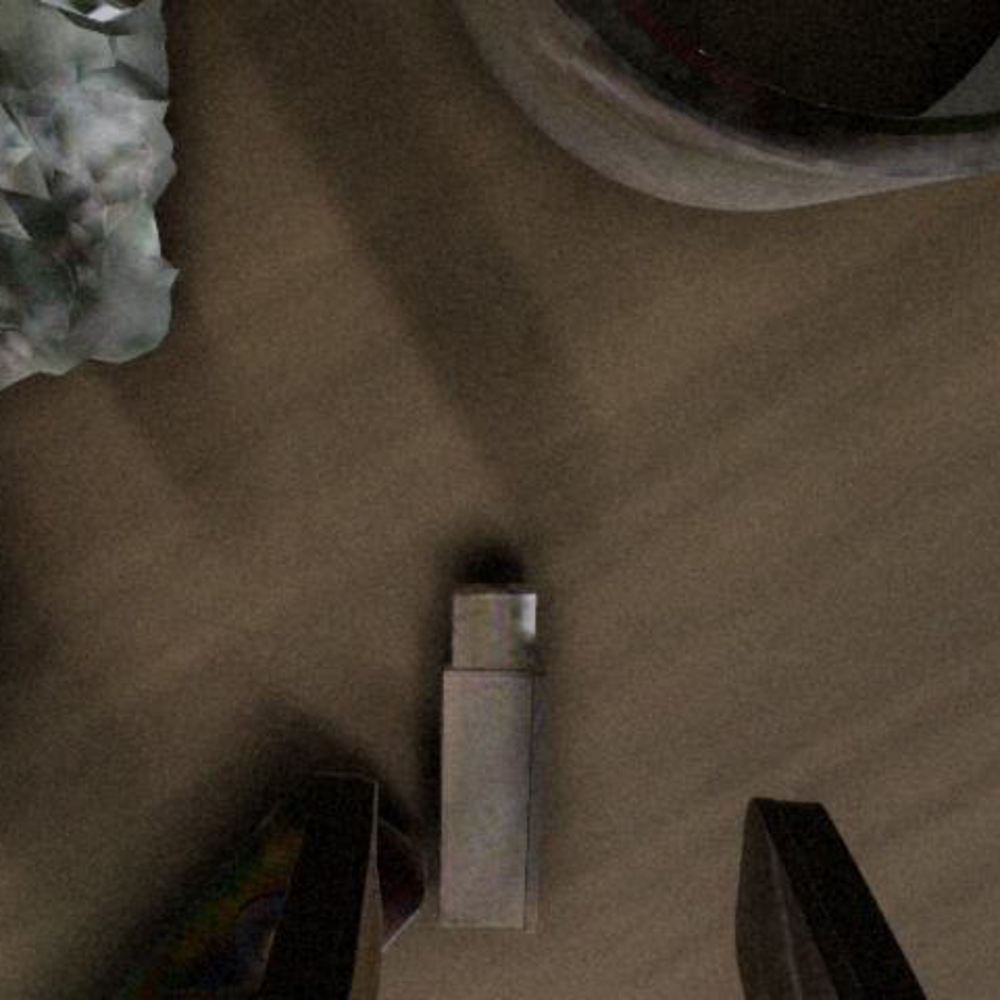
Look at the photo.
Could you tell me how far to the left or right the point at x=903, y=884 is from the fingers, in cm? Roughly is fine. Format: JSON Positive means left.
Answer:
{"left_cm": -6}
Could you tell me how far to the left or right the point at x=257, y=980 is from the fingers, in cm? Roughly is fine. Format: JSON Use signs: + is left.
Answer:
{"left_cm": 4}
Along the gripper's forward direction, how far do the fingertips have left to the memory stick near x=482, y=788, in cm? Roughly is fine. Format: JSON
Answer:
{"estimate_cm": 3}
